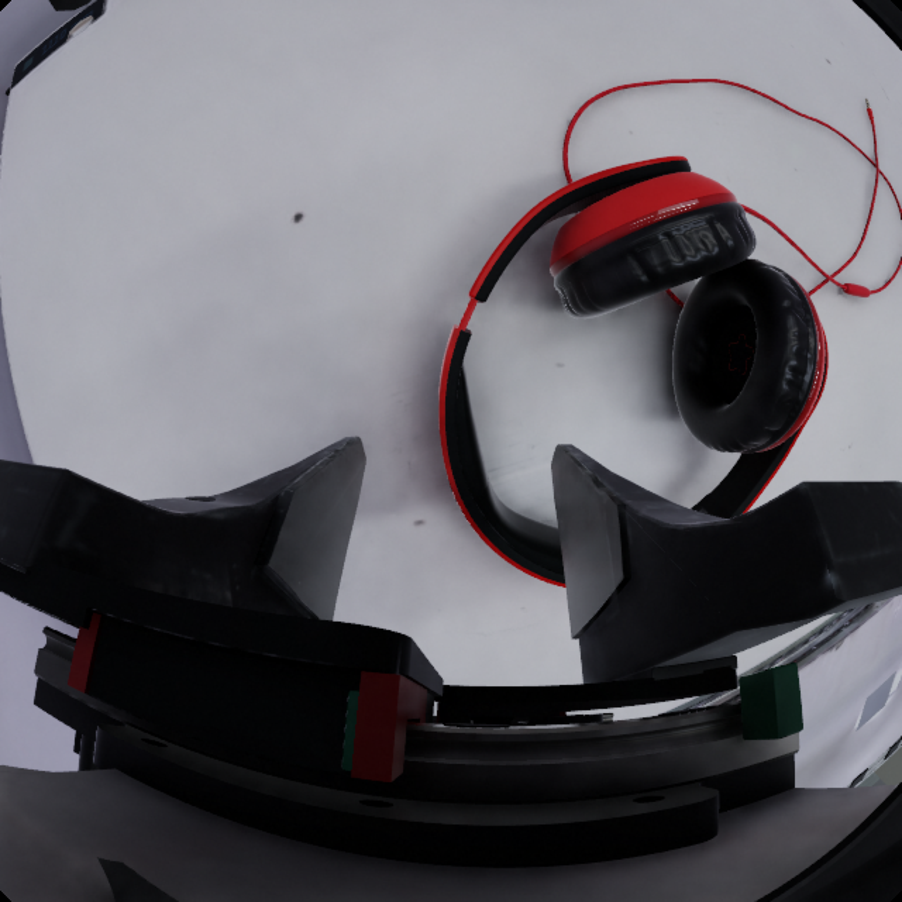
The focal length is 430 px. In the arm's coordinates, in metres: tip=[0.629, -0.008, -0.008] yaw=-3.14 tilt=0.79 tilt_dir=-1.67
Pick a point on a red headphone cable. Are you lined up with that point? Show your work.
Red headphone cable: at (860, 291)
Spot straight below the gripper: (452, 426)
Error right in the image ≈ 0.293 m
Error up in the image ≈ 0.101 m
Image right, in the arm's axes = (cos(yaw), sin(yaw)) = (cos(-3.14), sin(-3.14)) = (-1.000, -0.002)
Image up, in the arm's axes = (-sin(yaw), cos(yaw)) = (0.002, -1.000)
Move = error right × image right + error up × image up = 0.293 × (-1.000, -0.002) + 0.101 × (0.002, -1.000) = (-0.293, -0.102) m
Goal = tip + move = (0.629, -0.008) + (-0.293, -0.102) = (0.336, -0.110) m
Distance to move = √((-0.293)² + (-0.102)²) = 0.310 m
Lined up (within 0.02 m)? 0.310 ≥ 0.02, so no
